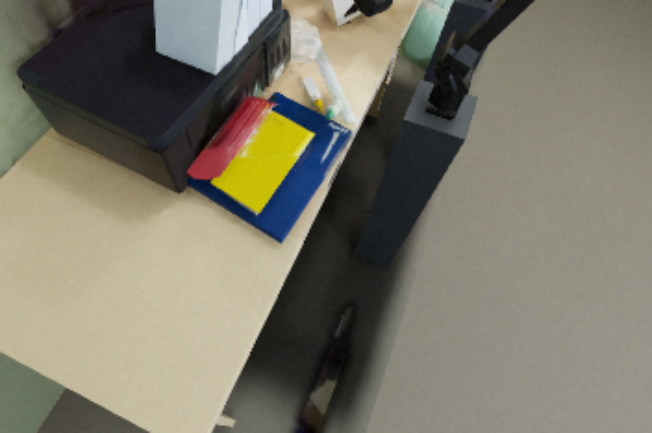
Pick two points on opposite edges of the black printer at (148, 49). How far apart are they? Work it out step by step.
Actual span ≈ 34.4 cm
Endpoints: (96, 6), (229, 115)
Apparent span = √((229 − 96)² + (115 − 6)²) = 172 px
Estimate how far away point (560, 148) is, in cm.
180.0
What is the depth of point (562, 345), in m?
1.381
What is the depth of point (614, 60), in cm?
209.5
